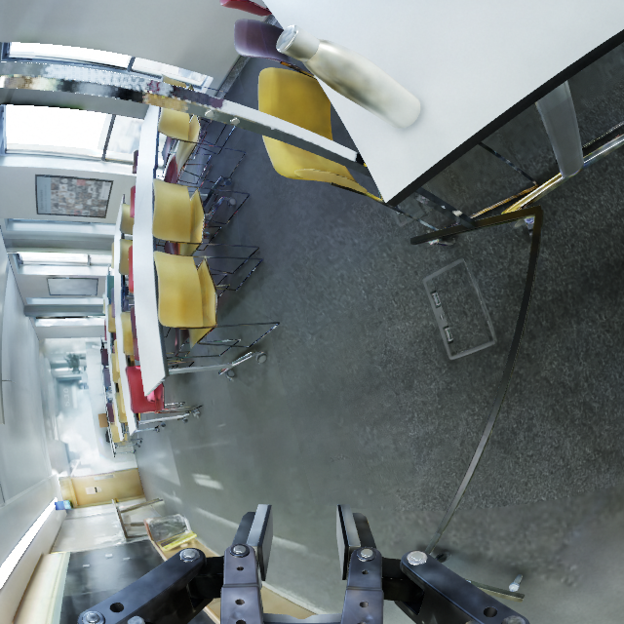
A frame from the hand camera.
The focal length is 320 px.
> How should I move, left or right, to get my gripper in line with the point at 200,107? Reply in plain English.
Left!
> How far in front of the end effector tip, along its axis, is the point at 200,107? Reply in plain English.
18.3 centimeters or so.
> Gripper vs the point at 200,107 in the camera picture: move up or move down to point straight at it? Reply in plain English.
Camera frame says up.
